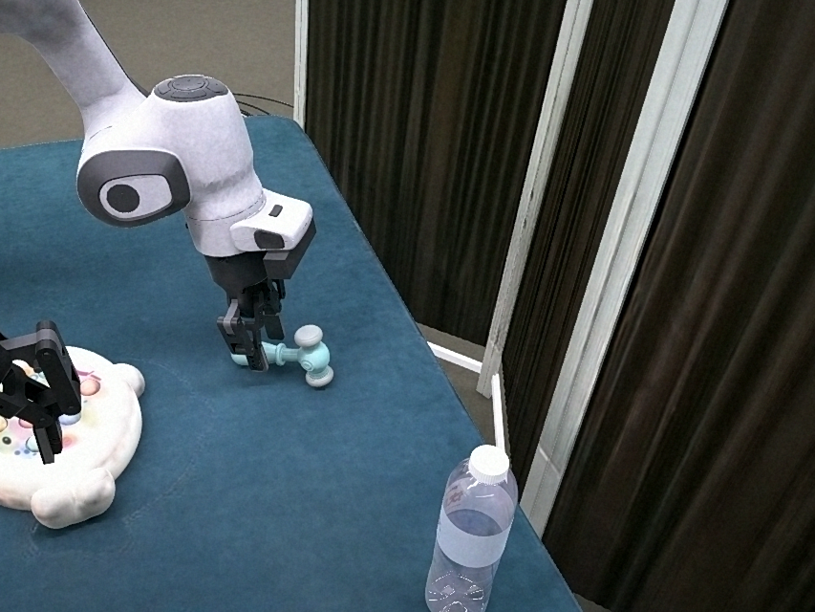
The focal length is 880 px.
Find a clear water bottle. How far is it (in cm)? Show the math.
Pixel: (468, 557)
Opposite edges: (436, 531), (504, 548)
Size in pixels = √((504 − 436)² + (548 − 531)²) = 70 px
Actual size ≈ 5.9 cm
Distance = focal length × actual size / size in pixels = 880 × 5.9 / 70 = 74.2 cm
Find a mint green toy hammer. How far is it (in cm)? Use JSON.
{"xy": [318, 352], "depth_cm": 102.4}
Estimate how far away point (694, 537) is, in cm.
132.2
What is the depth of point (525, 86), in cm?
156.9
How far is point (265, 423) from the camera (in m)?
1.011
